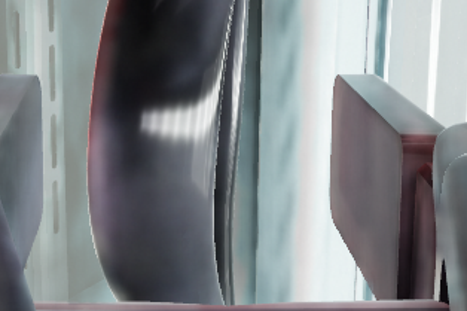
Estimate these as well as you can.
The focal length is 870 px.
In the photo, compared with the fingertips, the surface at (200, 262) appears lower.
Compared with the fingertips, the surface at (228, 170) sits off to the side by 0.01 meters to the right.
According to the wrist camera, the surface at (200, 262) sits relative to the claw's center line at 0.03 meters down.
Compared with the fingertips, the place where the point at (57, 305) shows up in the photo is lower.
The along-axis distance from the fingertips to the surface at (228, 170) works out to 0.03 meters.
